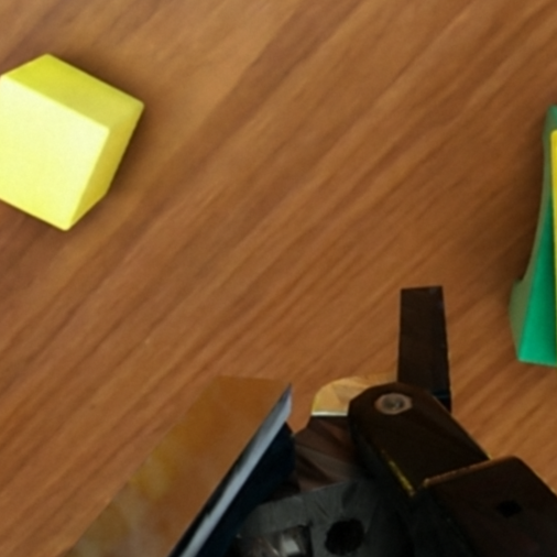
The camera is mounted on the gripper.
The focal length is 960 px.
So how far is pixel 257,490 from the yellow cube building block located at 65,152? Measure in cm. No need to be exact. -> Estimated: 14 centimeters.
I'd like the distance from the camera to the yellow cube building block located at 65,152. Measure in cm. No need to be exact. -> It's about 23 centimeters away.
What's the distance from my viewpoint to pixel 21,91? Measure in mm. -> It's 229 millimeters away.
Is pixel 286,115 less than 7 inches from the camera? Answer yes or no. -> No
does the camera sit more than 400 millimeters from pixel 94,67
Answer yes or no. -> No
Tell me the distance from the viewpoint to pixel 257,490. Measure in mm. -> Pixel 257,490 sits about 112 millimeters away.
